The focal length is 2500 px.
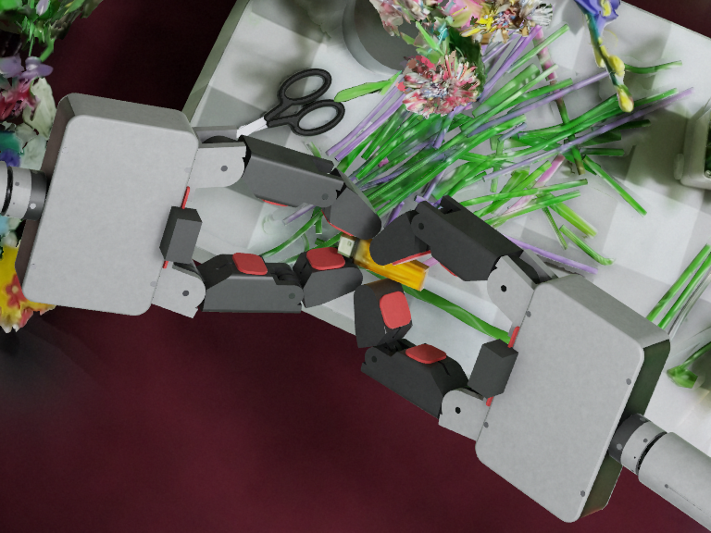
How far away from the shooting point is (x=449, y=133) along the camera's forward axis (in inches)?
92.25

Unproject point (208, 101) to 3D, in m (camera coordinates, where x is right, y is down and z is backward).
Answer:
(-0.134, -0.151, -2.287)

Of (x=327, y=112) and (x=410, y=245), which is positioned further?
(x=327, y=112)

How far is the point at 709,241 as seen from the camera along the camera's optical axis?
7.885ft

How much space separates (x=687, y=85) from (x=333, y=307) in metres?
0.413

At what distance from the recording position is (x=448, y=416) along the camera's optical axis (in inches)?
82.85

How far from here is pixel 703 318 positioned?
2397 mm

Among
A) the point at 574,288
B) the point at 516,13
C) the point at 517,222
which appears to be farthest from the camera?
the point at 517,222

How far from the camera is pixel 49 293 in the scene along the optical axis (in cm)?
209.3

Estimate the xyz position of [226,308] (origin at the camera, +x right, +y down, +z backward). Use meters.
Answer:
(-0.111, 0.036, -2.150)

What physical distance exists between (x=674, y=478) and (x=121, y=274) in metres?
0.495

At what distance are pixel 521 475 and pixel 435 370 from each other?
121mm

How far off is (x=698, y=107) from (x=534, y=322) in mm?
468

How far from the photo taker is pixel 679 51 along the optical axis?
2406 mm

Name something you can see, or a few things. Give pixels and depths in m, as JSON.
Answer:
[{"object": "thin translucent rod", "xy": [708, 278], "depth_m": 2.393}, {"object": "potted flowers", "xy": [414, 43], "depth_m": 2.139}, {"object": "purple rod", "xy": [388, 111], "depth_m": 2.310}]

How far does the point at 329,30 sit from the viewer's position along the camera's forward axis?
7.609 feet

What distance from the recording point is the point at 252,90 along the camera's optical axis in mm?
2298

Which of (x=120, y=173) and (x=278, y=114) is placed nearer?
(x=120, y=173)
